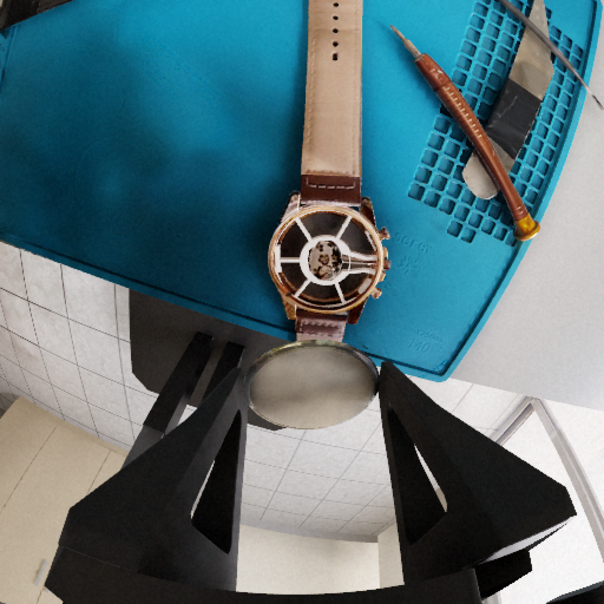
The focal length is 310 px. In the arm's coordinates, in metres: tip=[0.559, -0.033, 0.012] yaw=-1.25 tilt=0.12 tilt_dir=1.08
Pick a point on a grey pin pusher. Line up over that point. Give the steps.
Grey pin pusher: pixel (555, 52)
Spot straight below the gripper: (316, 319)
Gap right in the image ≈ 0.112 m
Gap up in the image ≈ 0.135 m
Image right, in the arm's axes = (cos(yaw), sin(yaw)) = (cos(-1.25), sin(-1.25)) = (0.315, -0.949)
Image up, in the arm's axes = (-sin(yaw), cos(yaw)) = (0.949, 0.315)
Move = gap right × image right + gap up × image up = 0.112 × (0.315, -0.949) + 0.135 × (0.949, 0.315) = (0.163, -0.064) m
New position = tip + move = (0.559, -0.033) + (0.163, -0.064) = (0.722, -0.097) m
Distance to move = √(0.163² + (-0.064)²) = 0.175 m
Lined up before moving (within 0.02 m)? 0.175 ≥ 0.02, so no
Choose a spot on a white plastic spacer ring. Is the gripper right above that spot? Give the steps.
White plastic spacer ring: pixel (310, 241)
Spot straight below the gripper: (316, 319)
Gap right in the image ≈ -0.002 m
Gap up in the image ≈ 0.038 m
Image right, in the arm's axes = (cos(yaw), sin(yaw)) = (cos(-1.25), sin(-1.25)) = (0.315, -0.949)
Image up, in the arm's axes = (-sin(yaw), cos(yaw)) = (0.949, 0.315)
Move = gap right × image right + gap up × image up = -0.002 × (0.315, -0.949) + 0.038 × (0.949, 0.315) = (0.035, 0.014) m
New position = tip + move = (0.559, -0.033) + (0.035, 0.014) = (0.594, -0.019) m
Distance to move = √(0.035² + 0.014²) = 0.038 m
Lined up (within 0.02 m)? 0.038 ≥ 0.02, so no
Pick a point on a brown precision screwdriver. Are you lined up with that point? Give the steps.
Brown precision screwdriver: pixel (522, 216)
Spot straight below the gripper: (316, 319)
Gap right in the image ≈ 0.092 m
Gap up in the image ≈ 0.053 m
Image right, in the arm's axes = (cos(yaw), sin(yaw)) = (cos(-1.25), sin(-1.25)) = (0.315, -0.949)
Image up, in the arm's axes = (-sin(yaw), cos(yaw)) = (0.949, 0.315)
Move = gap right × image right + gap up × image up = 0.092 × (0.315, -0.949) + 0.053 × (0.949, 0.315) = (0.079, -0.071) m
New position = tip + move = (0.559, -0.033) + (0.079, -0.071) = (0.638, -0.104) m
Distance to move = √(0.079² + (-0.071)²) = 0.106 m
Lined up (within 0.02 m)? 0.106 ≥ 0.02, so no
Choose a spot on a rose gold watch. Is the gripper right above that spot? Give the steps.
Rose gold watch: pixel (322, 191)
Spot straight below the gripper: (316, 319)
Gap right in the image ≈ 0.003 m
Gap up in the image ≈ 0.058 m
Image right, in the arm's axes = (cos(yaw), sin(yaw)) = (cos(-1.25), sin(-1.25)) = (0.315, -0.949)
Image up, in the arm's axes = (-sin(yaw), cos(yaw)) = (0.949, 0.315)
Move = gap right × image right + gap up × image up = 0.003 × (0.315, -0.949) + 0.058 × (0.949, 0.315) = (0.056, 0.015) m
New position = tip + move = (0.559, -0.033) + (0.056, 0.015) = (0.615, -0.018) m
Distance to move = √(0.056² + 0.015²) = 0.058 m
Lined up (within 0.02 m)? 0.058 ≥ 0.02, so no
